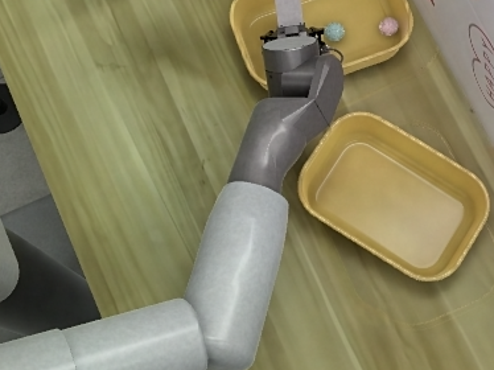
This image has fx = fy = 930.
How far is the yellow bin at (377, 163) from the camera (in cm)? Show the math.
True size ~ 25.1 cm
Edges: (316, 146), (472, 244)
Size in the image = sqrt((472 - 316)**2 + (244 - 146)**2) = 184 px
Distance = focal length * true size / size in the image = 930 * 25.1 / 184 = 126.9 cm
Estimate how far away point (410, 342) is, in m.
1.27
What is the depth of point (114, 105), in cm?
135.8
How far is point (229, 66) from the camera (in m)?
1.38
